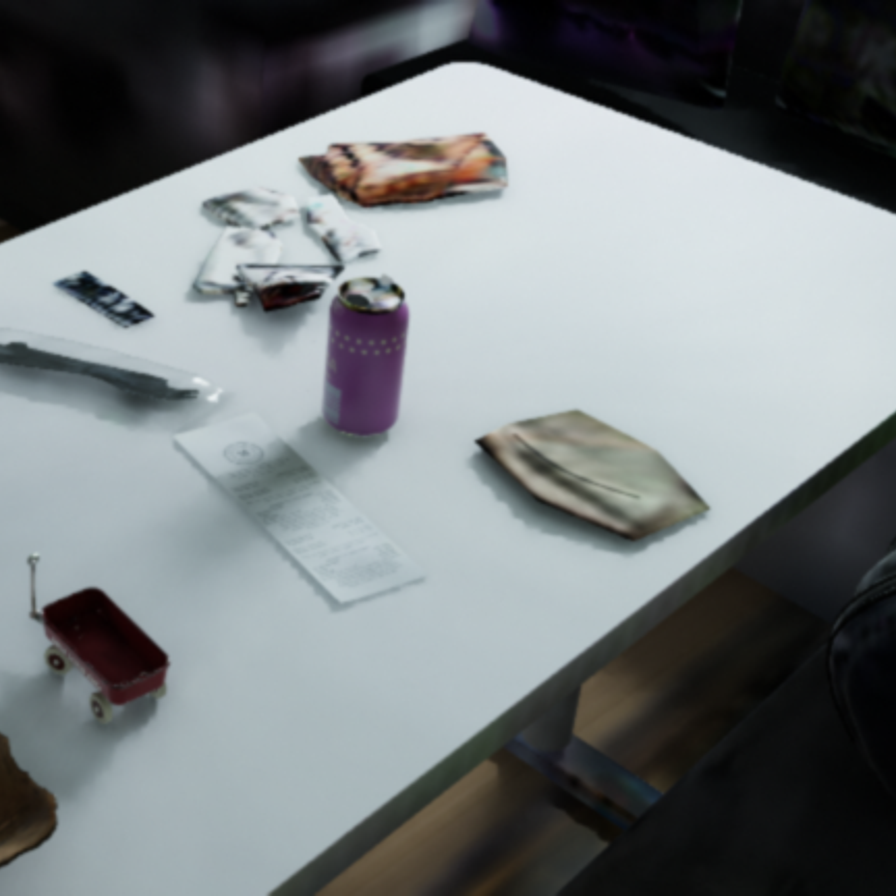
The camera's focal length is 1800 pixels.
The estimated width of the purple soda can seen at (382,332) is 0.2 feet.
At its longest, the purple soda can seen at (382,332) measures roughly 0.4 feet.
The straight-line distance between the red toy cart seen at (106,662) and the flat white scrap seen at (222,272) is 1.9 feet.
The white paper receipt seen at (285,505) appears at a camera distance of 4.6 feet.
